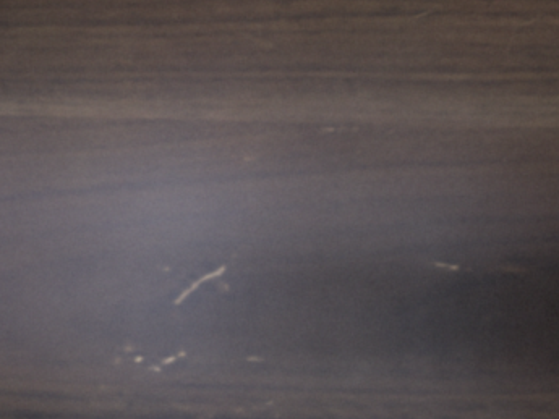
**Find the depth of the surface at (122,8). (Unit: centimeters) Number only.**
38.4

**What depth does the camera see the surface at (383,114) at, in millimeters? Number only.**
376

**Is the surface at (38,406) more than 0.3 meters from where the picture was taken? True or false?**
true

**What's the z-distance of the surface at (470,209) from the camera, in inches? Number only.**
14.7

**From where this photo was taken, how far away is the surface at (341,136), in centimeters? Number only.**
37.8

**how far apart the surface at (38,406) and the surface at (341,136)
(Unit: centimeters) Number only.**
13.8

